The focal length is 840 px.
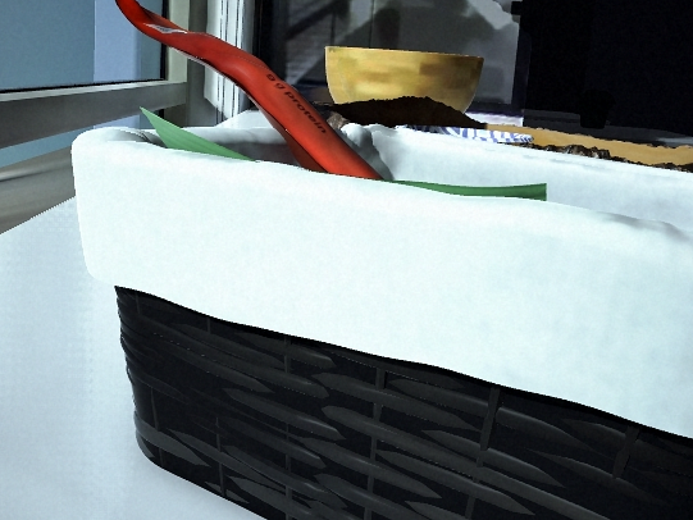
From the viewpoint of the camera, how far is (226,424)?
212 mm

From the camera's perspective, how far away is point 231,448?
0.696 ft

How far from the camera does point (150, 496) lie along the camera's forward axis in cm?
21.7

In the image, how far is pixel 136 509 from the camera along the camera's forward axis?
21.0 cm

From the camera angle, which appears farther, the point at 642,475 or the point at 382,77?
the point at 382,77

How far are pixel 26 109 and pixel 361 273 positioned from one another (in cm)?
78.8

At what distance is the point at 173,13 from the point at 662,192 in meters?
1.684

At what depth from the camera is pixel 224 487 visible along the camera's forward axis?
216mm

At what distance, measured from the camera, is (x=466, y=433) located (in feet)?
0.557

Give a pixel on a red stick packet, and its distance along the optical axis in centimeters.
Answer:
(308,144), 27.4 centimeters

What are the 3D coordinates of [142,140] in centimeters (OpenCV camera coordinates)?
(-5.5, -3.2, 22.5)

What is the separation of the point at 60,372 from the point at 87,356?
1.8 centimetres

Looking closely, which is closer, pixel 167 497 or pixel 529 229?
pixel 529 229

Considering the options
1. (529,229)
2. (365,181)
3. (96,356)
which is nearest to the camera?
(529,229)

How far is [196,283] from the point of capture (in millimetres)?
201

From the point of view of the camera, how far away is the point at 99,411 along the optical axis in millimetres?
265

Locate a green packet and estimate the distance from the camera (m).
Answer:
(201, 145), 0.201 m

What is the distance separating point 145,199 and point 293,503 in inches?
3.24

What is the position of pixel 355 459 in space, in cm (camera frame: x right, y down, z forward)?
(0.2, 4.4, 18.6)
